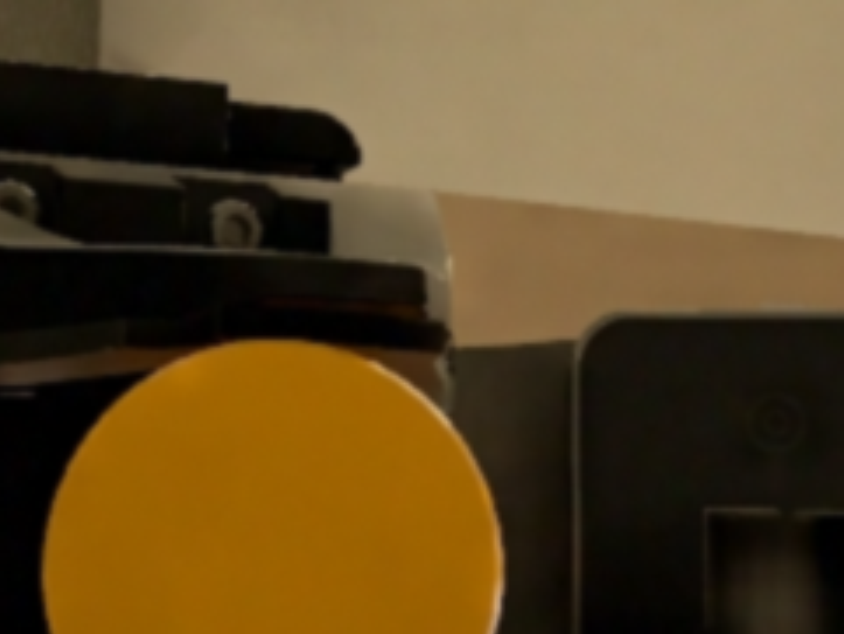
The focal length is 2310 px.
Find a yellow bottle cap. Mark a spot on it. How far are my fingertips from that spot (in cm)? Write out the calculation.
Where the fingertips would meet: pixel (302, 499), depth ≈ 10.7 cm
Yellow bottle cap: pixel (278, 541), depth ≈ 14.3 cm
Ahead = object depth - fingertip depth = 14.3 - 10.7 = 3.6 cm
Right of the fingertips ≈ -0.2 cm
Down from the fingertips ≈ 0.7 cm
Distance = √(ahead² + right² + down²) = √(3.6² + (-0.2)² + 0.7²) = 3.7 cm
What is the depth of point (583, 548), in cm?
23.1
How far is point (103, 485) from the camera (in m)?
0.143
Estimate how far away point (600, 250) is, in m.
1.689
